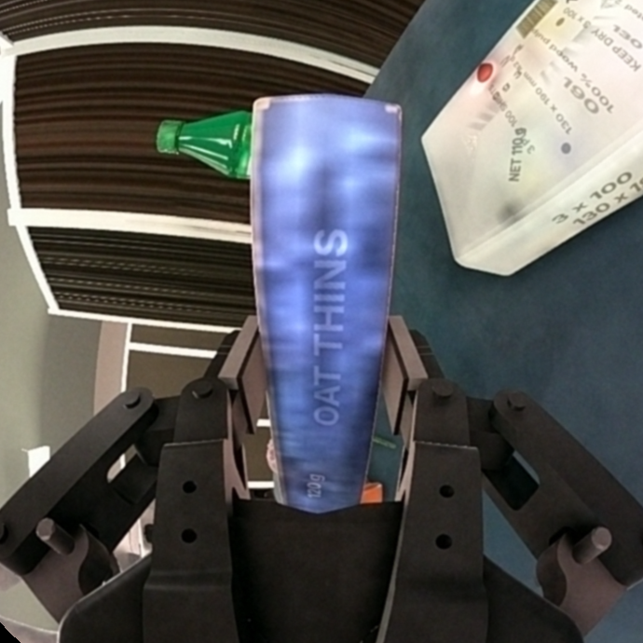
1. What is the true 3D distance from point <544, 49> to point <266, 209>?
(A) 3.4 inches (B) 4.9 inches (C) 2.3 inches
B
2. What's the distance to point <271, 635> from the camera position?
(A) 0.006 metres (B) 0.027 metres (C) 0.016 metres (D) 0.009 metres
B
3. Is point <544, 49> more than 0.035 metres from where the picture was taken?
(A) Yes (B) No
A
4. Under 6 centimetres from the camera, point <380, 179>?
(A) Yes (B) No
B
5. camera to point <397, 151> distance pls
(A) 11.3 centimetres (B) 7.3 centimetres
B
